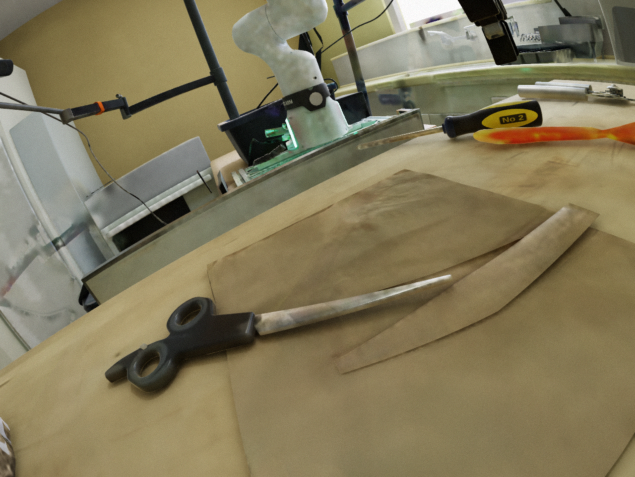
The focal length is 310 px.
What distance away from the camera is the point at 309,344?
4.45 inches

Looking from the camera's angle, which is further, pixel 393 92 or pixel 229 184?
pixel 393 92

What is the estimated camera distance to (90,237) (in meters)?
1.454

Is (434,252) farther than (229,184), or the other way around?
(229,184)

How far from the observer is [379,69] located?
187.8 centimetres

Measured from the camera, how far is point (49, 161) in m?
1.225

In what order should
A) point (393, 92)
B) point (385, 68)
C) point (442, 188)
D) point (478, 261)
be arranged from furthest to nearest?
point (385, 68) > point (393, 92) > point (442, 188) > point (478, 261)

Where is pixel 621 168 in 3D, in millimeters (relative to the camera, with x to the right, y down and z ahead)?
(200, -46, 130)

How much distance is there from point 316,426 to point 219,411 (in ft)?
0.131

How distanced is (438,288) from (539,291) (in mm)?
40

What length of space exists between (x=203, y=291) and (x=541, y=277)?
17.6cm

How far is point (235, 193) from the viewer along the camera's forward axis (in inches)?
20.89

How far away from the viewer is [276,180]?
557mm

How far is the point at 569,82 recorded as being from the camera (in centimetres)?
37.9

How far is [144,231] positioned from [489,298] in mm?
1785

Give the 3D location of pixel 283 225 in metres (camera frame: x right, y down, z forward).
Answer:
(-0.024, -0.009, 0.222)

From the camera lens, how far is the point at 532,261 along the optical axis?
0.102 metres
